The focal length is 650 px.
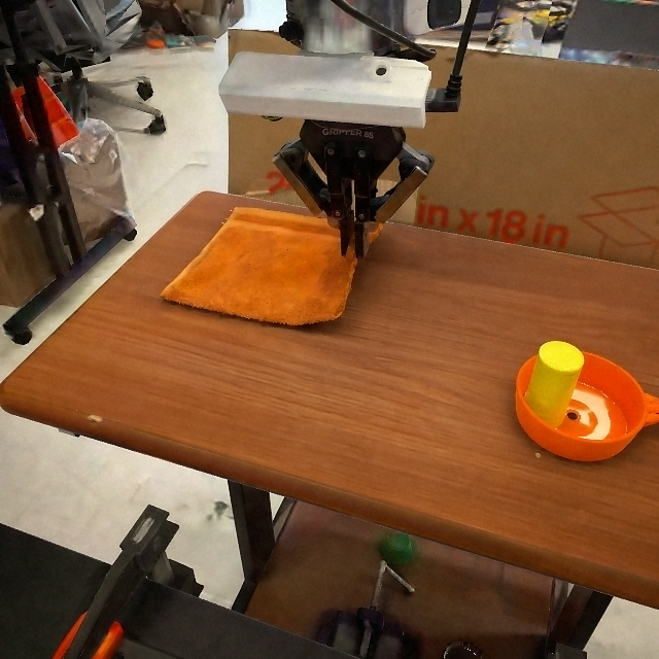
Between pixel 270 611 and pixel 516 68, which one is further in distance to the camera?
pixel 270 611

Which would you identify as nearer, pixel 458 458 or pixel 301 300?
pixel 458 458

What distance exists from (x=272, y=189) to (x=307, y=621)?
0.71 meters

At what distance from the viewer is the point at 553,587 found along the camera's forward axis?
44.12 inches

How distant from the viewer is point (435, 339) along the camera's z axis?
1.811 ft

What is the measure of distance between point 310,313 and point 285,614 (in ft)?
2.35

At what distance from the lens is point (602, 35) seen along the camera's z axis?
124.1cm

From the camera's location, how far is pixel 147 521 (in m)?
0.42

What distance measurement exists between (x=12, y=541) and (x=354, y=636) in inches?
27.79

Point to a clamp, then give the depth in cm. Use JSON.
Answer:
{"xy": [116, 587], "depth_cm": 39.8}

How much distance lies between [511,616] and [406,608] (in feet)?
0.56

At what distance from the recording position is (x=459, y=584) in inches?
44.01

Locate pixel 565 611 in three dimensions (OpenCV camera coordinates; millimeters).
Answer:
(347, 414, 962)

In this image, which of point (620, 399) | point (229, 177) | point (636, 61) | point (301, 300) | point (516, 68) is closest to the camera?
point (620, 399)

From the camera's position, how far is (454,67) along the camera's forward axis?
1.247ft

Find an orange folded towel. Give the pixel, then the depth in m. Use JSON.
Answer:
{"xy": [307, 274], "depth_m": 0.610}

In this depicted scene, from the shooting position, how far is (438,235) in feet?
2.22

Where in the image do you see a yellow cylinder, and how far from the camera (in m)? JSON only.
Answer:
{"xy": [550, 378], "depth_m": 0.436}

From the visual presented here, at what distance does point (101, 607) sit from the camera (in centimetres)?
38.5

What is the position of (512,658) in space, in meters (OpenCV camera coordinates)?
(0.286, 0.514, 1.023)
